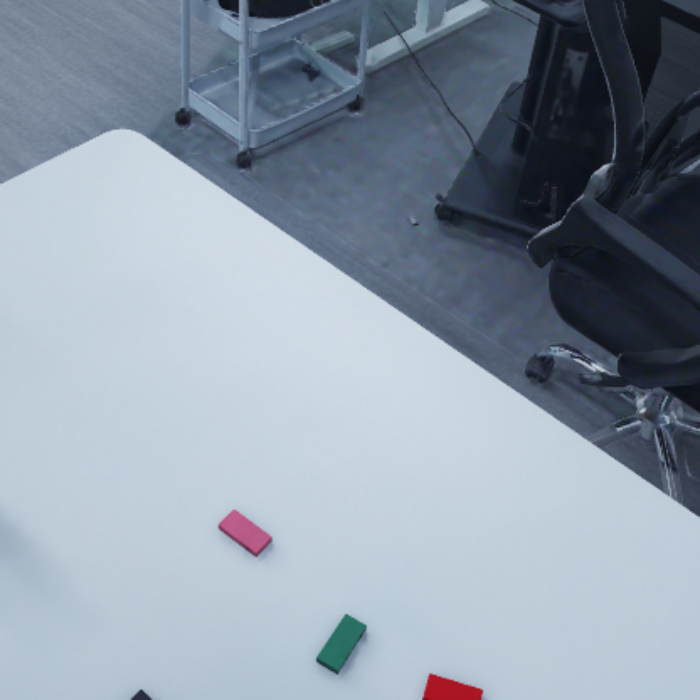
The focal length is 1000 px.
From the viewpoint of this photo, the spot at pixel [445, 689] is 81 cm away.
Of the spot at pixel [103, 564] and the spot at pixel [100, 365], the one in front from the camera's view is the spot at pixel [103, 564].
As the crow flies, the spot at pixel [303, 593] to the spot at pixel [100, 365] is 31 cm.
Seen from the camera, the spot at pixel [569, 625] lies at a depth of 86 cm.
